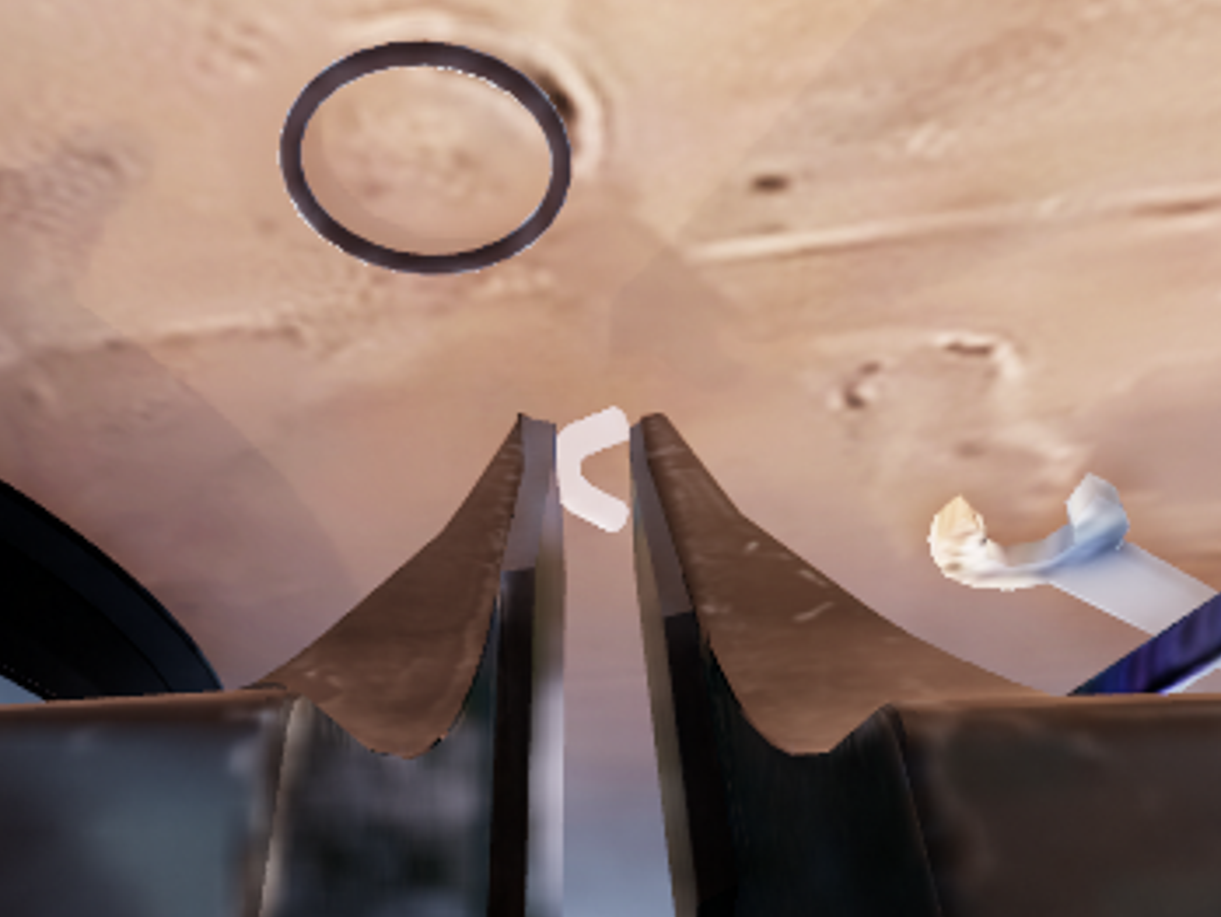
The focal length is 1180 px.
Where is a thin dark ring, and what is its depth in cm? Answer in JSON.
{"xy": [369, 61], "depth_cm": 11.4}
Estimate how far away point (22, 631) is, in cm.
18.0
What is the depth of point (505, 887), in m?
0.079
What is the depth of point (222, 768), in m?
0.031
